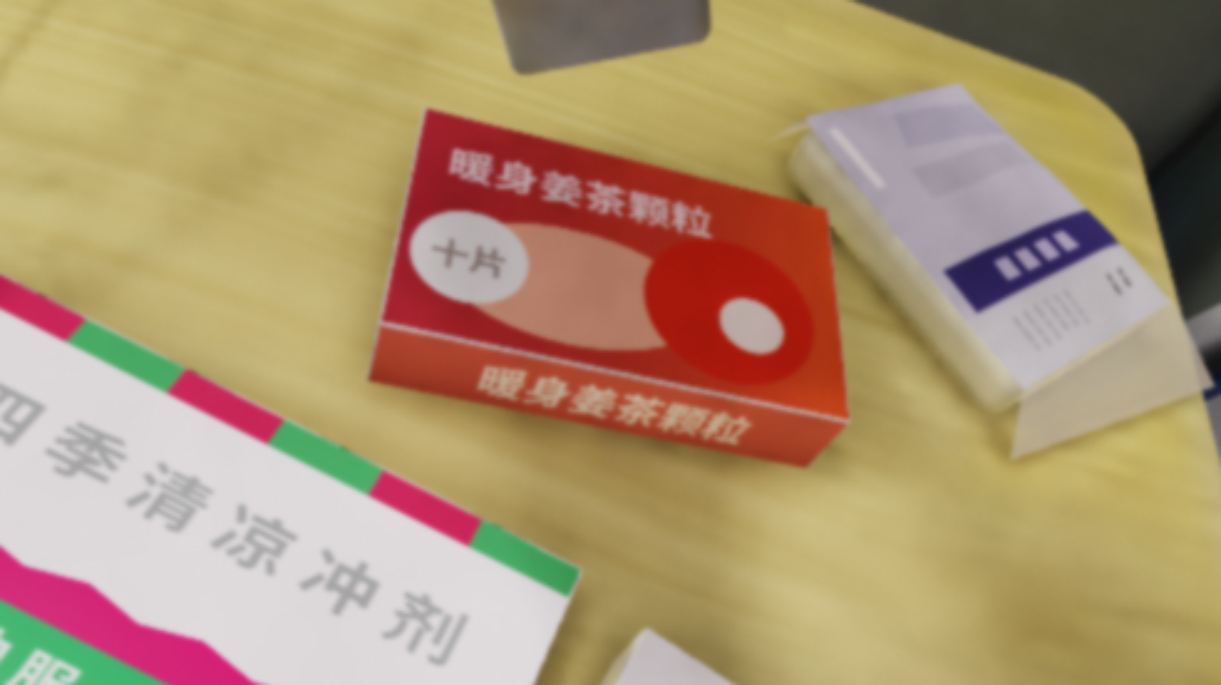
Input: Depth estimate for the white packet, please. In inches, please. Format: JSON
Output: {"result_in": 11.6}
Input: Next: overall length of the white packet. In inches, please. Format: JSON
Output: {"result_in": 4.5}
